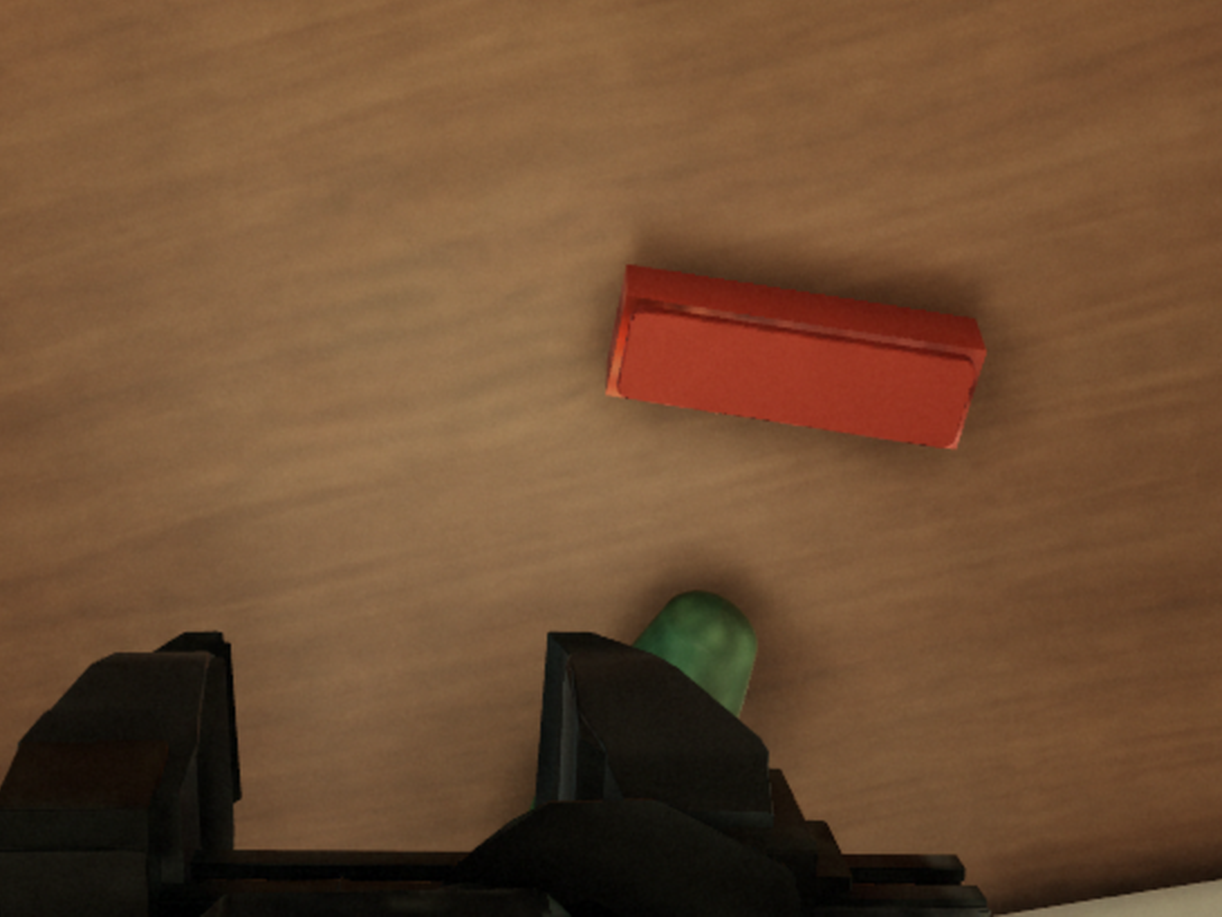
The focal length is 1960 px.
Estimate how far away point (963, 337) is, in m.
0.258
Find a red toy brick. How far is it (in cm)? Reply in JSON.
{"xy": [655, 341], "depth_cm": 25.7}
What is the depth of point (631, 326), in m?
0.257
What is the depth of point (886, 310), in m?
0.262
